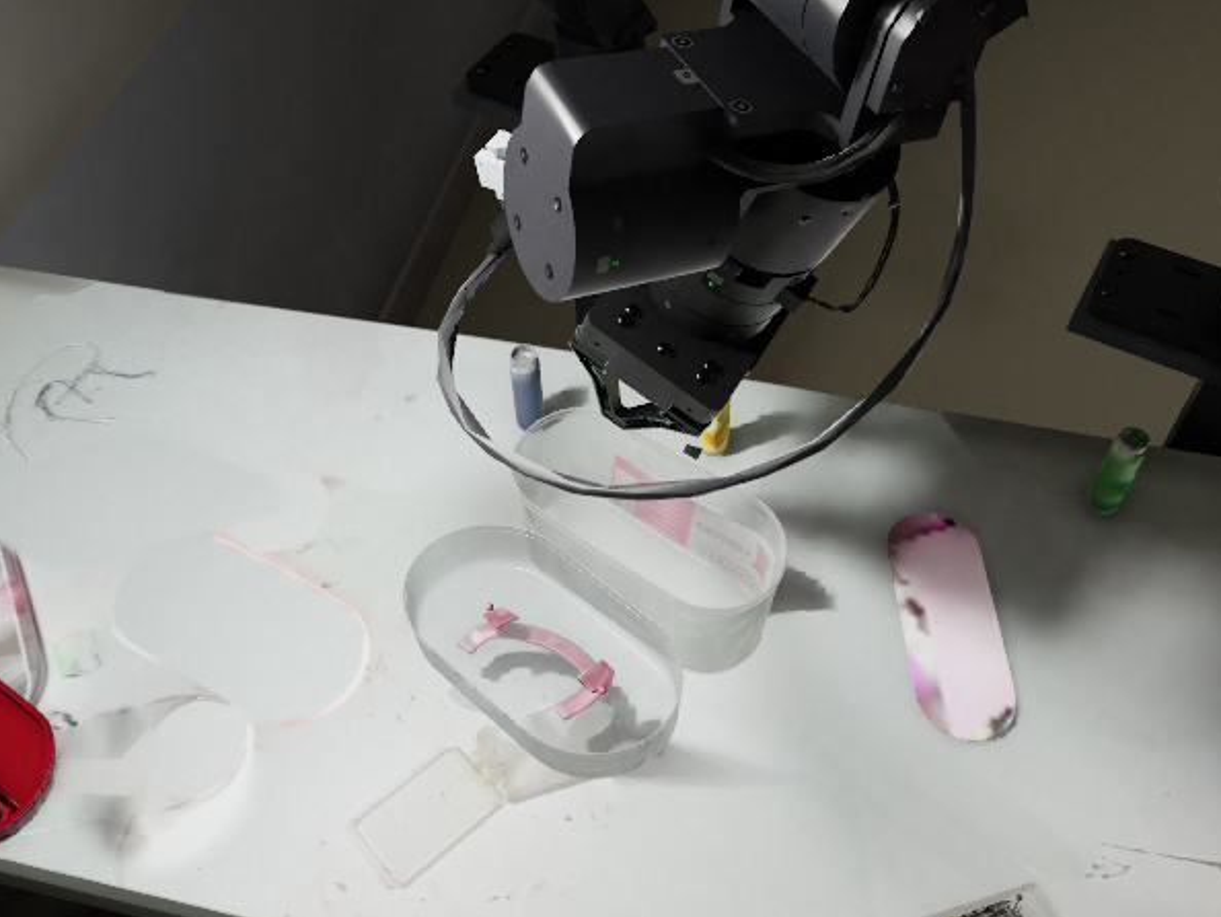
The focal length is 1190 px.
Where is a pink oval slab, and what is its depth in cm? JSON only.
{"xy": [940, 603], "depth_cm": 61.0}
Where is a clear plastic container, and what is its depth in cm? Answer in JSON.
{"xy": [551, 615], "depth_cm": 58.1}
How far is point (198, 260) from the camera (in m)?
1.200
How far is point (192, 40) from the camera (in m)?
1.124
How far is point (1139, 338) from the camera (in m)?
0.706
